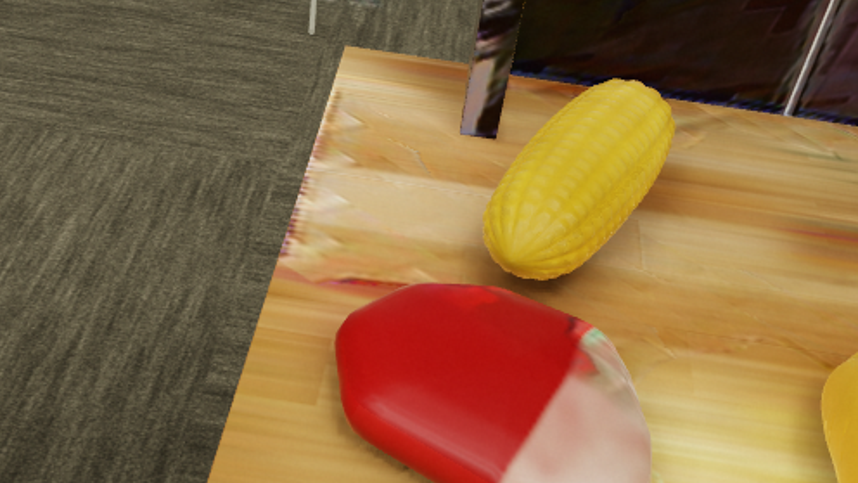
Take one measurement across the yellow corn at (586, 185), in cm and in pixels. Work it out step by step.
True size ≈ 3.5 cm
Edge pixels: (532, 138), (625, 220)
Size in pixels = √((625 - 532)² + (220 - 138)²) = 124 px
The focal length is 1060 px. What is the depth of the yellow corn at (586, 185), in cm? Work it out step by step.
Depth = focal length · true size / size in pixels = 1060 · 3.5 / 124 = 29.9 cm
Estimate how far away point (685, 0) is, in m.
0.348
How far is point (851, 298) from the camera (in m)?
0.298
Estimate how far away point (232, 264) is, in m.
1.181
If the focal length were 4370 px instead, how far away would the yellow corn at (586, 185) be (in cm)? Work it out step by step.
Depth = focal length · true size / size in pixels = 4370 · 3.5 / 124 = 123.3 cm
